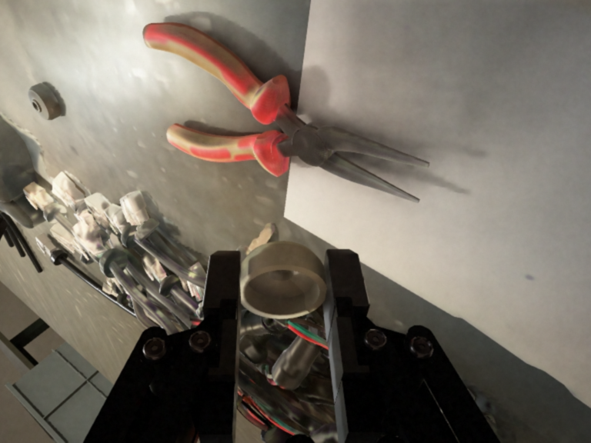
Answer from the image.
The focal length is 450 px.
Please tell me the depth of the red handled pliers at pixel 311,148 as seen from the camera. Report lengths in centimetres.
20.0 cm.
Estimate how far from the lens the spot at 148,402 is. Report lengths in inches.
4.1 in.
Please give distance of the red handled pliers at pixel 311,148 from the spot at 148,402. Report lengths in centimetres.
12.9 cm.
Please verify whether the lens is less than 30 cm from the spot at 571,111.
Yes.
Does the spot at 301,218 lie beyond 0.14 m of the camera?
Yes.
